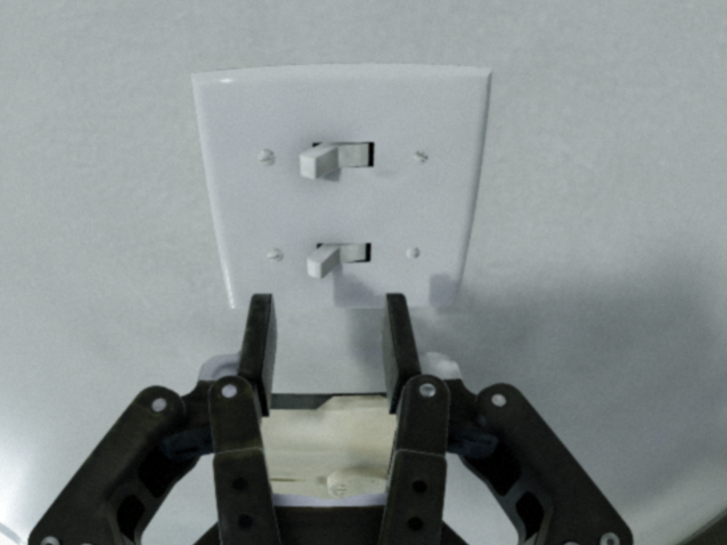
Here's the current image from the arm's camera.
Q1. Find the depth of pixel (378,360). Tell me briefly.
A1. Close to 23.8 centimeters.

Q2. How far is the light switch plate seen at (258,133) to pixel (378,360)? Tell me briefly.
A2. About 14.1 centimeters.

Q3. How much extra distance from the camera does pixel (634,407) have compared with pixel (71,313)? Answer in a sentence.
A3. My estimate is 9.7 centimeters.

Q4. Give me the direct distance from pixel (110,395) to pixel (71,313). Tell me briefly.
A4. Just about 7.7 centimeters.

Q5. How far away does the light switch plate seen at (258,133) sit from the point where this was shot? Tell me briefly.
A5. Around 15.2 centimeters.

